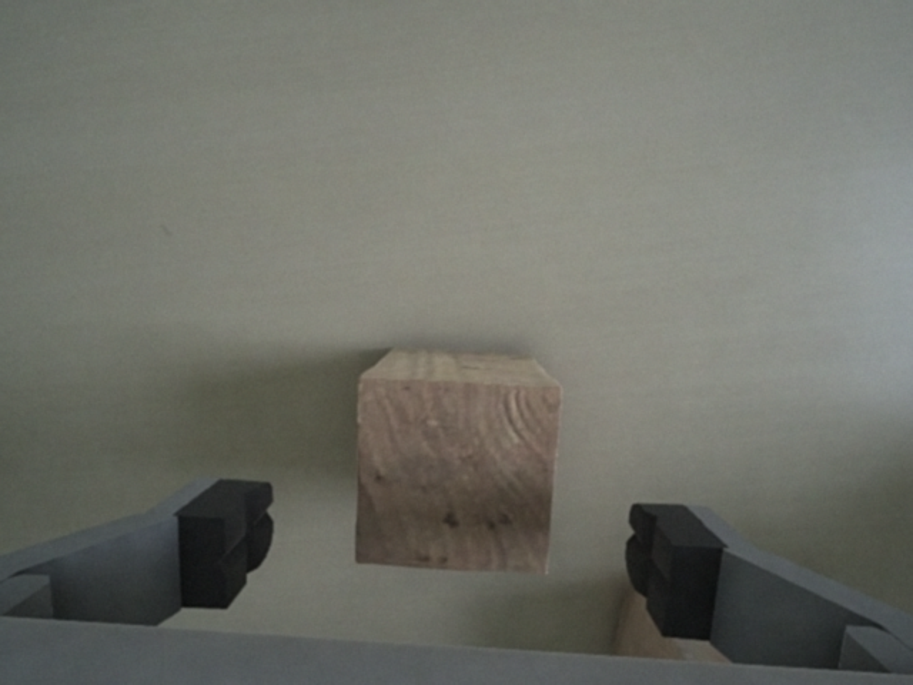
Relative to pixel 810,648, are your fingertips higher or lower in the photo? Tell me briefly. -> The fingertips are higher in the photo.
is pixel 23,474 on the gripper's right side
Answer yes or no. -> No.
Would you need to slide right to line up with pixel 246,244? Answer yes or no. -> No.
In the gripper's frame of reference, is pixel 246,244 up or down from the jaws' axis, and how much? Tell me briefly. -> You'd move 6.7 centimeters up.
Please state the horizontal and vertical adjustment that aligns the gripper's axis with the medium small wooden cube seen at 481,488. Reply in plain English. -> Needs 0.8 centimeters to the right and 0.2 centimeters up to point at the medium small wooden cube seen at 481,488.
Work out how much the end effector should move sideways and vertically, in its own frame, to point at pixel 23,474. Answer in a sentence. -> Move the gripper 16.9 centimeters to the left and 2.0 centimeters down.
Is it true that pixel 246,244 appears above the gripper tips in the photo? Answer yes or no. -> Yes.
